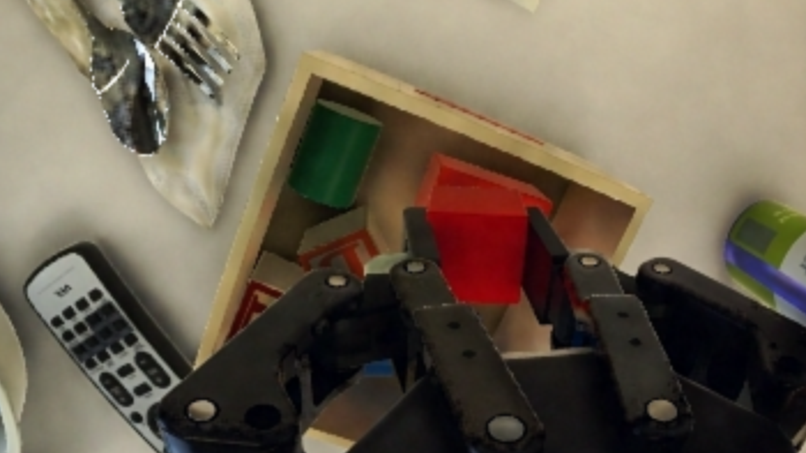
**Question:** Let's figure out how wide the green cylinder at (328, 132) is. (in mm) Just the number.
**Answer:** 27

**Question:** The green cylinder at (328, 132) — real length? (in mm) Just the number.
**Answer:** 39

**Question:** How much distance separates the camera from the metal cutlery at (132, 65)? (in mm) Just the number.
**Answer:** 217

